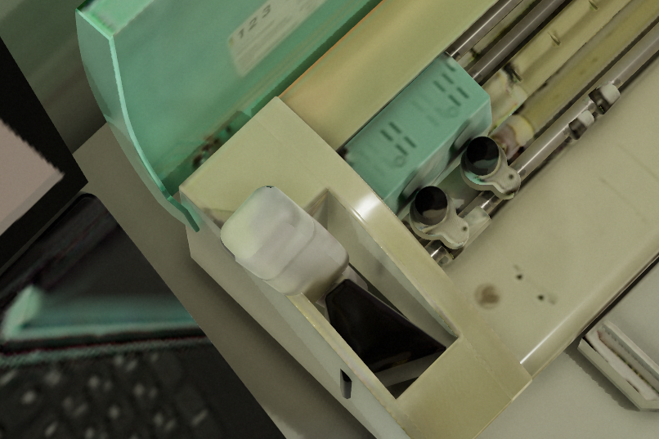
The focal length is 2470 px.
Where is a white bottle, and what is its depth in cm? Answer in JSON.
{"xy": [293, 263], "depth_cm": 119.0}
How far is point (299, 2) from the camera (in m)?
1.278
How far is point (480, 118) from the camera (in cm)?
128.2
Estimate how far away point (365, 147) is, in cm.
126.3
